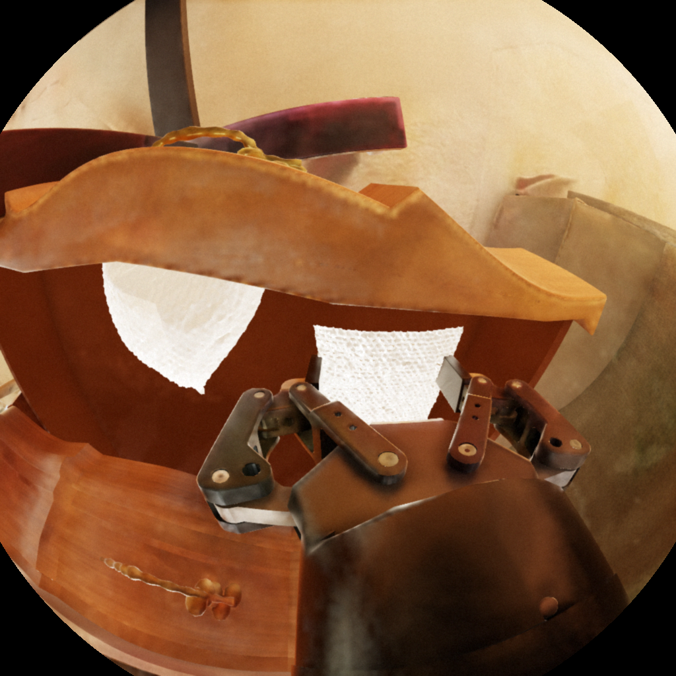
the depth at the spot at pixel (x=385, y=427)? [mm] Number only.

95

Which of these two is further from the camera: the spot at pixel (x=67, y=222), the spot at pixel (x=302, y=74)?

spot at pixel (x=302, y=74)

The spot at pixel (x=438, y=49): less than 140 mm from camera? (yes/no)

no

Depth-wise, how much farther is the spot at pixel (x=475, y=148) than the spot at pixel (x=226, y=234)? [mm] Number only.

297

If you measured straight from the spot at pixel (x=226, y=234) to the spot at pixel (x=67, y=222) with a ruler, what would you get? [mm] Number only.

73

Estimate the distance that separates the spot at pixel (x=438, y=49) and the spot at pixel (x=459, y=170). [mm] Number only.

253

